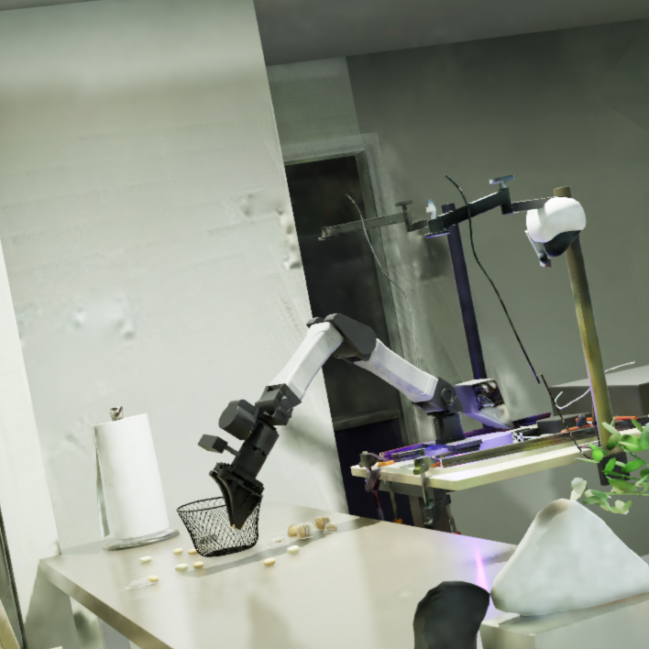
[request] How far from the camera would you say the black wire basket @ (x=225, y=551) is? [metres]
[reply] Roughly 3.07 m.
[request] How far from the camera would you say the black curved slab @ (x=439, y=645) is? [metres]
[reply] Roughly 1.46 m.
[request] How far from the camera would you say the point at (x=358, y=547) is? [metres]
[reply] Roughly 2.83 m.
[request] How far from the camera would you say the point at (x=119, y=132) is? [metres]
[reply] Roughly 4.45 m.
